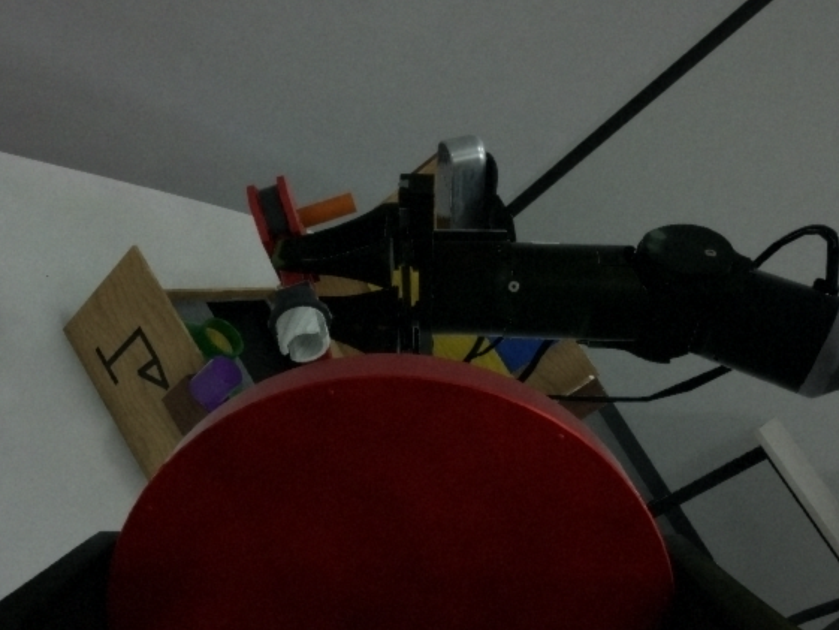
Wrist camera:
Robot, how far forward along the approach axis is the lamp stem @ [299, 328] from your fingertips, in mm? Return JSON.
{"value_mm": 239}
Would the gripper have to move left or right to meet the lamp stem @ [299, 328]? Return JSON.
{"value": "left"}
my fingertips and the orange cylinder @ [346, 201], less than 500mm apart? Return JSON.
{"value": true}
